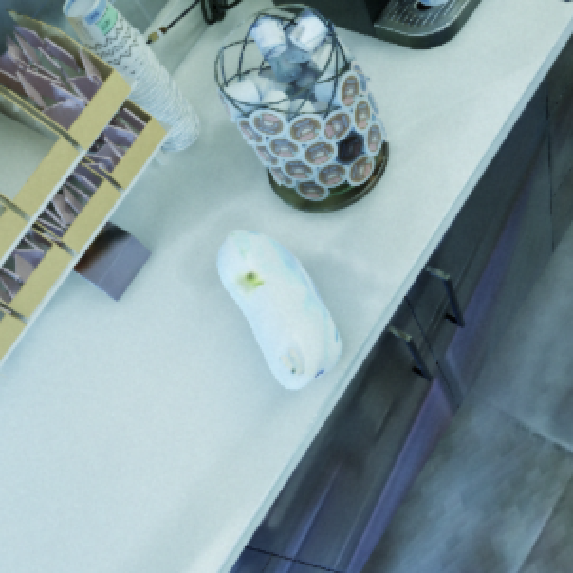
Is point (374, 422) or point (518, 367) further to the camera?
point (518, 367)

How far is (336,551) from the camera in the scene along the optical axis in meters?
1.439

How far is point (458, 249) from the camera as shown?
48.30 inches

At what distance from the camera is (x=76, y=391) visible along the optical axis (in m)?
1.136

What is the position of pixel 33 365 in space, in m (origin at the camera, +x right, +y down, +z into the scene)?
(-0.426, 0.133, 1.182)

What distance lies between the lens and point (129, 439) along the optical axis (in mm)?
1078

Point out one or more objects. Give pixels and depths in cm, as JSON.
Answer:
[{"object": "coffee pod carousel", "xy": [270, 122], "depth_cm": 91.3}]

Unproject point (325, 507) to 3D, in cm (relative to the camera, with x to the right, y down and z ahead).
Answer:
(5.7, 36.3, 126.6)

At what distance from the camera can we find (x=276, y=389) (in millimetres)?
1041

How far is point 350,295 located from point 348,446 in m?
0.292

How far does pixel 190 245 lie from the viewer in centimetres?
117.7

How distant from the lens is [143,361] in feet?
3.679

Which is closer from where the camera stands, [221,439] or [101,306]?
[221,439]

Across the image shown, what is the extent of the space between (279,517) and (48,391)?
409 mm

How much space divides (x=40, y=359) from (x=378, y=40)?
781 millimetres

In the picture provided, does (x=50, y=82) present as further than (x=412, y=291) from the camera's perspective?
No

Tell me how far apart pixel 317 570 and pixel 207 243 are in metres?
0.647

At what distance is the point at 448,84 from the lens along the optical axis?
3.758 feet
